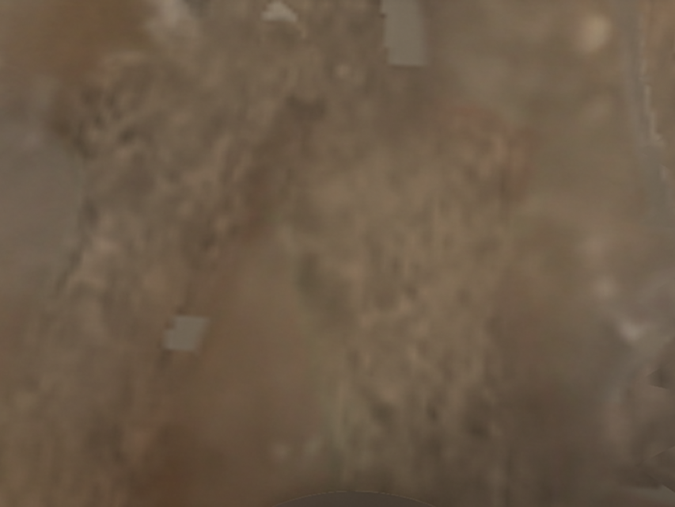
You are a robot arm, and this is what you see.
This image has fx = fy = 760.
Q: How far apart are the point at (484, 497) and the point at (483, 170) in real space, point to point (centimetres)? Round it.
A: My estimate is 5 cm.
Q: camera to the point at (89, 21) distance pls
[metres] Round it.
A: Its depth is about 0.14 m.
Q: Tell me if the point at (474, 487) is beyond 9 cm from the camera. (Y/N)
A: Y
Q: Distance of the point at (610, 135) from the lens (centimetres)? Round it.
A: Around 13 cm.
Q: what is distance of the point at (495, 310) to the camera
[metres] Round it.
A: Somewhere near 0.12 m.
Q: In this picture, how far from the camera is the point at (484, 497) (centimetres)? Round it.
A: The point at (484, 497) sits about 12 cm away.
